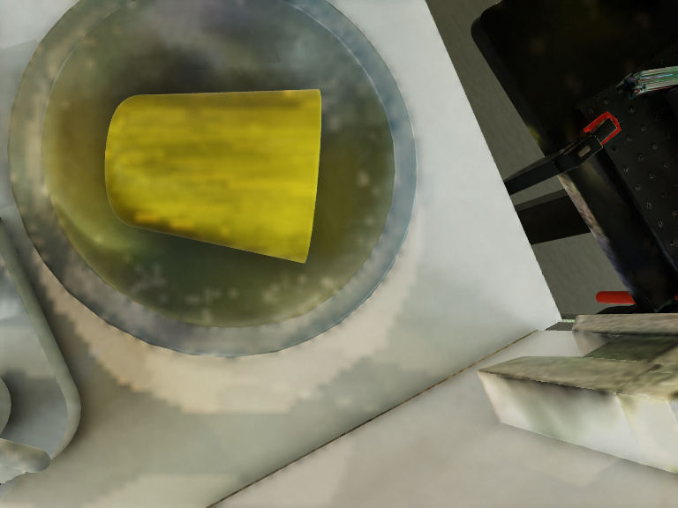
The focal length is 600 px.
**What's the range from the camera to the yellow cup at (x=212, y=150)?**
~0.235 m

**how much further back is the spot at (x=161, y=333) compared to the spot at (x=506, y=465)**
~0.068 m

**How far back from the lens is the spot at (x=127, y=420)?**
~0.226 m

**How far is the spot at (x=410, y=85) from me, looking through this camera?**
~0.274 m

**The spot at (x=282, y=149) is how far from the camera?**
~0.235 m

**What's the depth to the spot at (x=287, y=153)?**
~0.234 m

